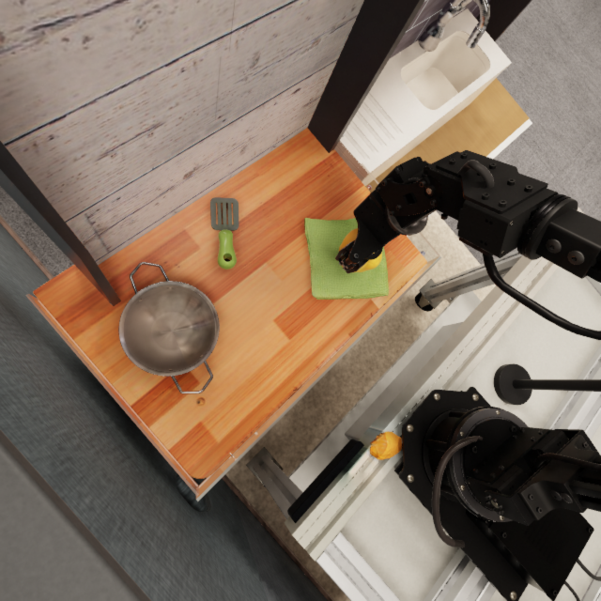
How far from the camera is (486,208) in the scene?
235 millimetres

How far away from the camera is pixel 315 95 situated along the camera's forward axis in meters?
0.453

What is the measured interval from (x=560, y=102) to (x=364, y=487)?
1.671m

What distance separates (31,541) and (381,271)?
1.407 feet

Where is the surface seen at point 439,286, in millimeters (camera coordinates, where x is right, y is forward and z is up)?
(354, 979, 35)

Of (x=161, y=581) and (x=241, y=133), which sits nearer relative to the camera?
(x=161, y=581)

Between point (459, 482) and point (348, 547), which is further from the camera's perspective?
point (348, 547)

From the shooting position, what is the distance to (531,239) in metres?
0.234

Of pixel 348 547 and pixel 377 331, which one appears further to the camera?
pixel 377 331

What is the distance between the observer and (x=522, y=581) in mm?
451

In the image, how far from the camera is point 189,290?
0.419 m

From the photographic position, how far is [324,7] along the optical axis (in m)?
0.314

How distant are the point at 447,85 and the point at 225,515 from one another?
81.0 cm

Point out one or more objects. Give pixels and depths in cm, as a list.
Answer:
- wok (187,326): 43.6 cm

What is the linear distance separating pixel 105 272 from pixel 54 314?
6.5 cm

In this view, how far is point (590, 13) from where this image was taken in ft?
5.321

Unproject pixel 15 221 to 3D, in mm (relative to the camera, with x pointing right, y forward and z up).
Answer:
(-660, 893, 184)

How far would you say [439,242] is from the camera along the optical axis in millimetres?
1192
